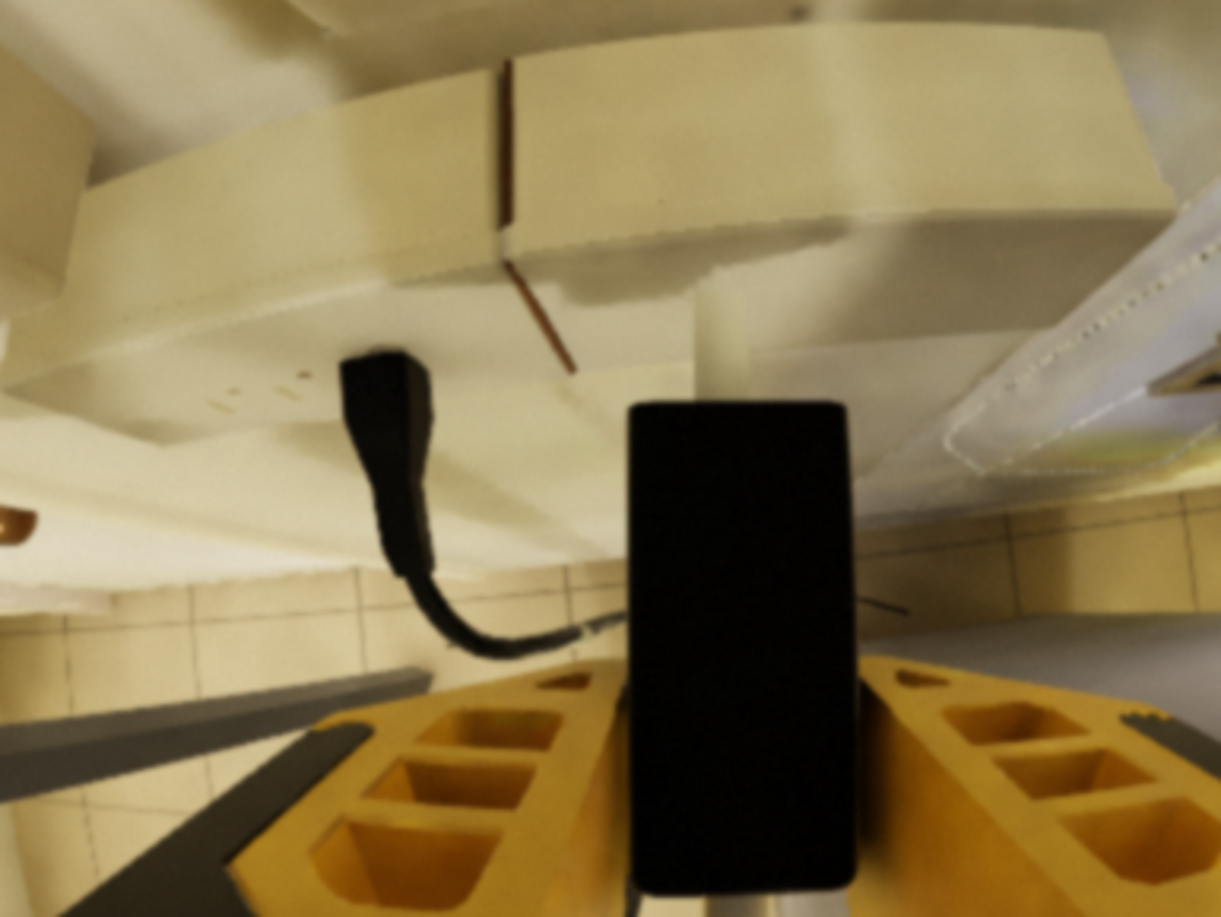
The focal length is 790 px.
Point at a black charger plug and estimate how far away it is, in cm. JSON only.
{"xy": [753, 493], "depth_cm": 7.4}
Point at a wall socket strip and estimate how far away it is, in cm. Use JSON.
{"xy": [997, 169], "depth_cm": 12.1}
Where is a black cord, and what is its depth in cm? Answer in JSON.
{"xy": [531, 645], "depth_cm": 21.4}
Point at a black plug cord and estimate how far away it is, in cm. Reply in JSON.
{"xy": [369, 391], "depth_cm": 14.9}
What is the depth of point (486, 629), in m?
1.368
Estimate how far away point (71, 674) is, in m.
1.395
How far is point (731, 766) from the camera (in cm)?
7.0
